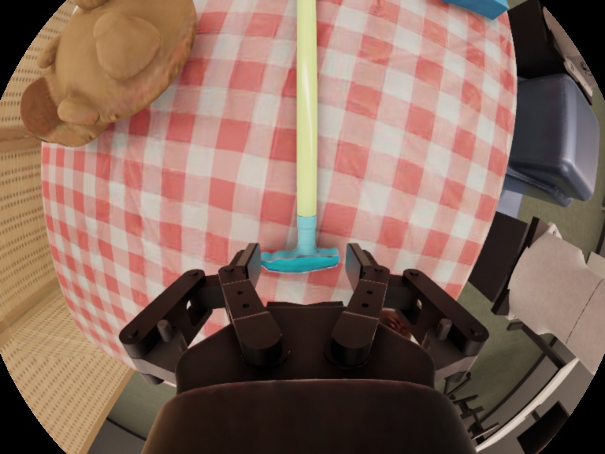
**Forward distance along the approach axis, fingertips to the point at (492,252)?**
12.2 cm

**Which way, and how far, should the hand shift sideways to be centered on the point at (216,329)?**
Left: 11.6 cm

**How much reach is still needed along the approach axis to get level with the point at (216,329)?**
7.2 cm

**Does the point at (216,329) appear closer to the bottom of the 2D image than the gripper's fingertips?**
Yes

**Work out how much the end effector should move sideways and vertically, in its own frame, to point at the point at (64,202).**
Left: 37.4 cm; up: 3.9 cm

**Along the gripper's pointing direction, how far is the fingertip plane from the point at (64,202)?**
7.4 cm

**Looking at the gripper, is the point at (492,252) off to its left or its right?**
Right

